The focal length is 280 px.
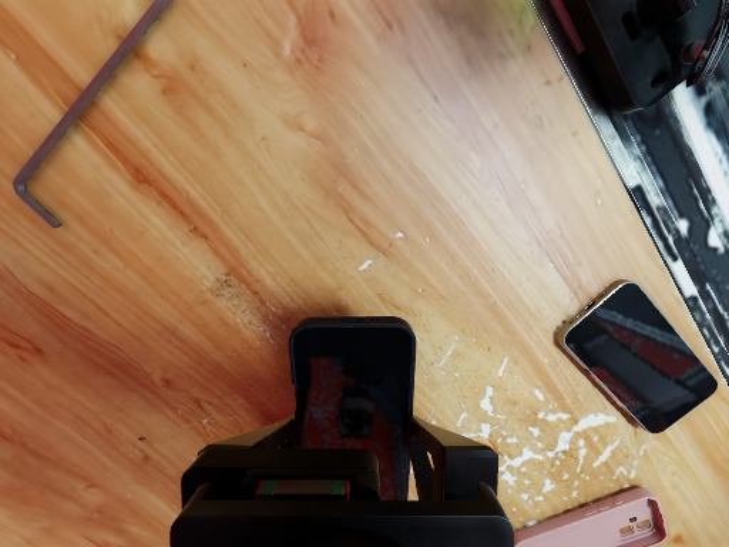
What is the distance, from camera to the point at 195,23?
166mm

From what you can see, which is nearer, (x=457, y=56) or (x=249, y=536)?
(x=249, y=536)

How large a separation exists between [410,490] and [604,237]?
282mm

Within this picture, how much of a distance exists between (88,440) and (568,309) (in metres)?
0.419

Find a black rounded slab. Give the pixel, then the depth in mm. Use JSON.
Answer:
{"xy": [409, 328], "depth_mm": 160}

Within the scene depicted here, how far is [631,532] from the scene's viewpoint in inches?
11.80

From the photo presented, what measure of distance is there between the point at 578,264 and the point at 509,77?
0.474 feet

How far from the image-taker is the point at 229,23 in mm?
167

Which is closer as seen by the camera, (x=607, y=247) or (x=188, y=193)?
(x=188, y=193)

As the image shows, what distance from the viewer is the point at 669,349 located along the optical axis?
0.758 feet

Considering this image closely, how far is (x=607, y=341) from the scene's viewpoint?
0.227 m

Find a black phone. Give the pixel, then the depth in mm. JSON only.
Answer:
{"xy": [649, 391], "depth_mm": 240}

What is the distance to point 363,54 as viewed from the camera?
0.569 ft

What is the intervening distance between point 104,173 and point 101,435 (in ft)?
0.716

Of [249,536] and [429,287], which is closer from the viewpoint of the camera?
[249,536]

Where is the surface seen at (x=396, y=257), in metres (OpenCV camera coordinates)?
(0.024, -0.012, 0.210)

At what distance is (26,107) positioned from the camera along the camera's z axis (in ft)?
0.573

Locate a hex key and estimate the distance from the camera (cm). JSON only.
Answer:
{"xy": [98, 80], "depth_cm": 16.7}

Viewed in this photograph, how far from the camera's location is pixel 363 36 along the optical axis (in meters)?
0.171

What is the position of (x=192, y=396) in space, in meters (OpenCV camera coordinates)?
(-0.144, 0.103, 0.234)
